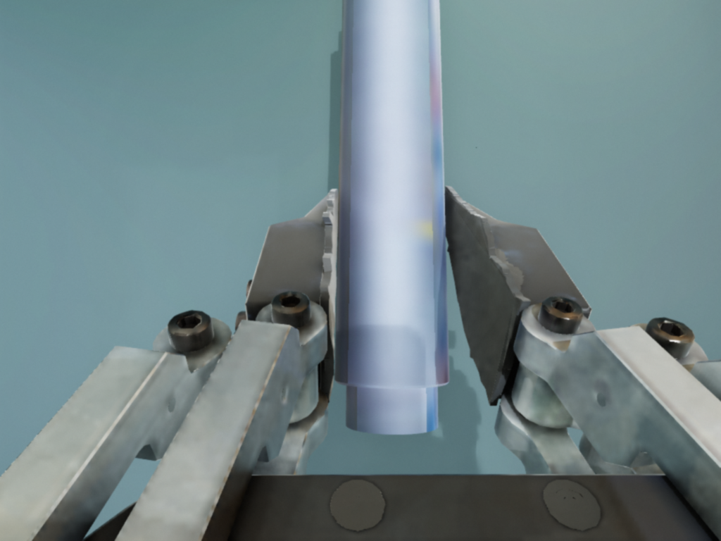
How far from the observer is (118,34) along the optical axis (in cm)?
15.8

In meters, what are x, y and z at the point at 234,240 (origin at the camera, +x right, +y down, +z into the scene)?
(-0.040, -0.009, 0.153)

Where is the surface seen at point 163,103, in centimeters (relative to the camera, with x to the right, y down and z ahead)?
(-6.4, -5.4, 15.7)

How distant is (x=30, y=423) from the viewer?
0.444 ft

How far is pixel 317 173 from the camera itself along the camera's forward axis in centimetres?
15.6

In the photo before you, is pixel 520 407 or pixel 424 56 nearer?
pixel 520 407

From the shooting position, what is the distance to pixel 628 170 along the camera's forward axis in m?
0.15

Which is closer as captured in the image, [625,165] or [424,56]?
[424,56]

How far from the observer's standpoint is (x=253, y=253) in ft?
0.50

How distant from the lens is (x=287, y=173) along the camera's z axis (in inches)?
6.14

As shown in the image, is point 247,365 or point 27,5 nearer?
point 247,365

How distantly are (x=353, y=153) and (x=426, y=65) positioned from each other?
2.7 cm

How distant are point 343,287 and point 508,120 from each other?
8.8 cm

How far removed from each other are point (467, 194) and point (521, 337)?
96 mm

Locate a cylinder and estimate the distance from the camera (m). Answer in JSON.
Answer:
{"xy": [408, 252], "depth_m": 0.108}

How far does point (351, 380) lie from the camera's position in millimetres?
108

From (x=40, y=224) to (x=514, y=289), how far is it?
0.469 ft

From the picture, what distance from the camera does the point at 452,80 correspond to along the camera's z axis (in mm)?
161
